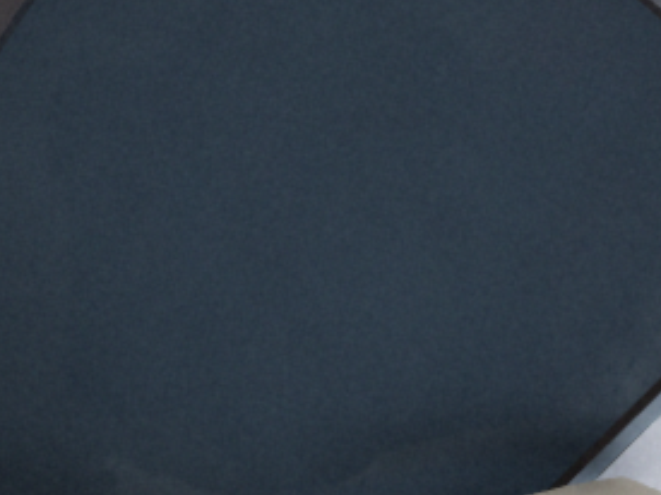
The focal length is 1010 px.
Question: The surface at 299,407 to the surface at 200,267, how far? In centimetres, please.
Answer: 1.8 centimeters.

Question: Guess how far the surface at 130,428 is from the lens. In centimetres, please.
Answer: 10.5 centimeters.

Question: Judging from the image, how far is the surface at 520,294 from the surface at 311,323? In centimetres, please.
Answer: 2.1 centimeters.

